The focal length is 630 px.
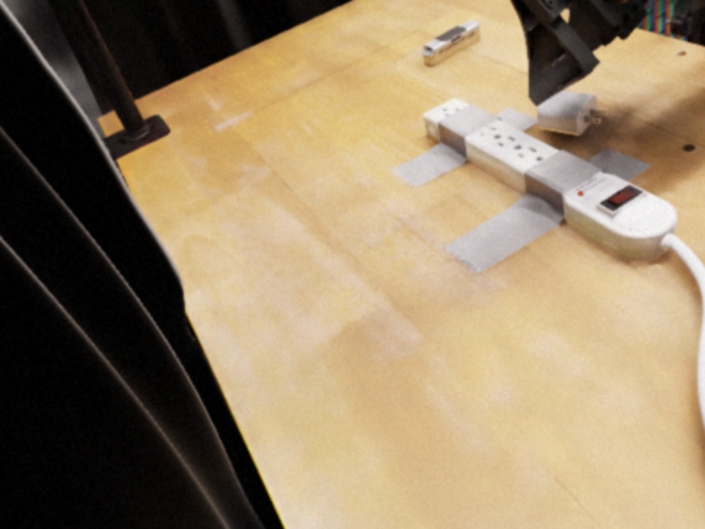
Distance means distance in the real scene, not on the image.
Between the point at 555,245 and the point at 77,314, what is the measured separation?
1.203 feet

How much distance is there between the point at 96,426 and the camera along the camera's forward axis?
0.26 metres

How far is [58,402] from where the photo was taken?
0.783 ft

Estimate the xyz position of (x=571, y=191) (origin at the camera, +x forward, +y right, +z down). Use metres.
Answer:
(0.504, 0.177, -0.059)

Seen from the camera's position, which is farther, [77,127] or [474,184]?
[474,184]

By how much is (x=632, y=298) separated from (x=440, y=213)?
18.7 cm

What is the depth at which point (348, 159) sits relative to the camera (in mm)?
682

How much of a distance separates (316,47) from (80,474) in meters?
0.81

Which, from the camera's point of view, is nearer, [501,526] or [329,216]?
[501,526]

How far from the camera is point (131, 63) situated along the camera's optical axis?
38.12 inches

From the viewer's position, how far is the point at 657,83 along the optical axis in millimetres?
632

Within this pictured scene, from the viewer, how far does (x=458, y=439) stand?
40.2 cm

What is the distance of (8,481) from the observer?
0.22 m

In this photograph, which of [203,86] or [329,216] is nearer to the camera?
[329,216]

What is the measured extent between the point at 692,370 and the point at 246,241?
40.0 centimetres

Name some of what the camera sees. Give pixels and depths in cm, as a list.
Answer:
- white power strip (641,216): 45.8 cm
- duct tape (535,204): 53.6 cm

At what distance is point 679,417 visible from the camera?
1.228 ft

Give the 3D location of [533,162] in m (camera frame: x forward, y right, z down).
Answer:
(0.545, 0.159, -0.090)
